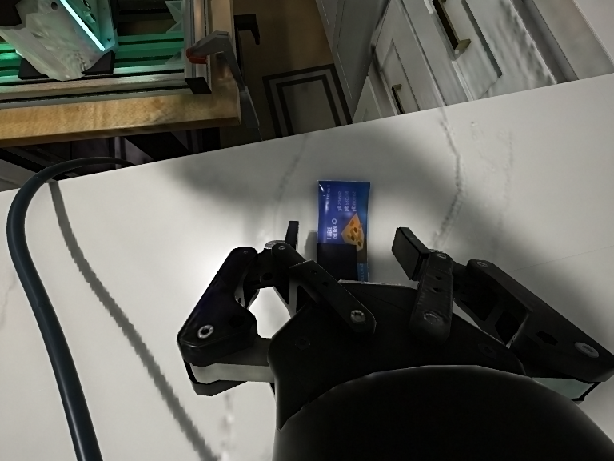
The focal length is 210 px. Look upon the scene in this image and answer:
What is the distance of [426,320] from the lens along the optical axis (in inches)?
2.86

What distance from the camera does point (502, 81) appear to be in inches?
15.08

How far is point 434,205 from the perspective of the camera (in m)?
0.210

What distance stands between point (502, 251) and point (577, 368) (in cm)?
16.5

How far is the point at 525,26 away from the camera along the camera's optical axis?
33.5 centimetres

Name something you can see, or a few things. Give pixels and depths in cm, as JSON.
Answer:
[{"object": "dark cable", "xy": [42, 302], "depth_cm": 14.7}]

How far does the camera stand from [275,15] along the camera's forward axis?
4.699ft

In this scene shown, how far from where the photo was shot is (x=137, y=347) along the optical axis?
0.181 metres

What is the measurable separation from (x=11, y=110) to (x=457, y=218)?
2.701 ft

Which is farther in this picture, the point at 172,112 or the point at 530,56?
the point at 172,112

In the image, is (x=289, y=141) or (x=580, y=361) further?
(x=289, y=141)

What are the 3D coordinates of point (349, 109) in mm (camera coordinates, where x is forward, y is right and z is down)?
(1128, 225, -638)

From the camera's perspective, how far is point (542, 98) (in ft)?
0.777

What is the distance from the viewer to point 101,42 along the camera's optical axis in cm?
41.8

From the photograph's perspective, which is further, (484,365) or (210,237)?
(210,237)

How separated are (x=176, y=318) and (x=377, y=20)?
3.291 feet

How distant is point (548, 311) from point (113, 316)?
0.935 feet

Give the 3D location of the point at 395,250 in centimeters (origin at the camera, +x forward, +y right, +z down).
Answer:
(15.9, 6.6, 1.5)
